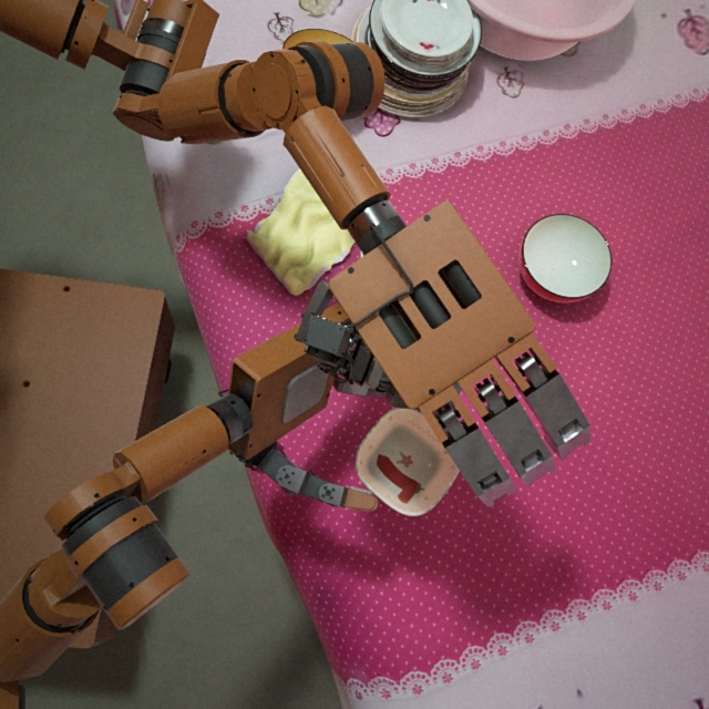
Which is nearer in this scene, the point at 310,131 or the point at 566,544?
the point at 310,131

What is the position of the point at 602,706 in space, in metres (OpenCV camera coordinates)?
(0.310, 0.440, 0.833)

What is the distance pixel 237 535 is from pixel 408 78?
913mm

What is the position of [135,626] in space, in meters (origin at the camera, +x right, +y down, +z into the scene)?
(-0.417, 0.519, 1.270)

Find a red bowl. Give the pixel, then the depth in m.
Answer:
(553, 255), 1.011 m

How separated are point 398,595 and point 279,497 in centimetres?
19.7

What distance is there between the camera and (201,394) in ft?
4.692

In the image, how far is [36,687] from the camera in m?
1.216

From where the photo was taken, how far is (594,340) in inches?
39.11

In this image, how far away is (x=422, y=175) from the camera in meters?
1.047

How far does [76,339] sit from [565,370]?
79.1 centimetres

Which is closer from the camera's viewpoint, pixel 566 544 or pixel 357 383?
pixel 357 383

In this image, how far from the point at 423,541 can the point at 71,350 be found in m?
0.663

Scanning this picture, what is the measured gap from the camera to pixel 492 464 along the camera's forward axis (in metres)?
0.536

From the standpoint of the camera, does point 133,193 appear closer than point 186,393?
No

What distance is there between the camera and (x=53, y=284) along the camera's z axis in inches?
45.10

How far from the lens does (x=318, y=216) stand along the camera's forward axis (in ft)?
3.206

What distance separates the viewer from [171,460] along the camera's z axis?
1.852ft
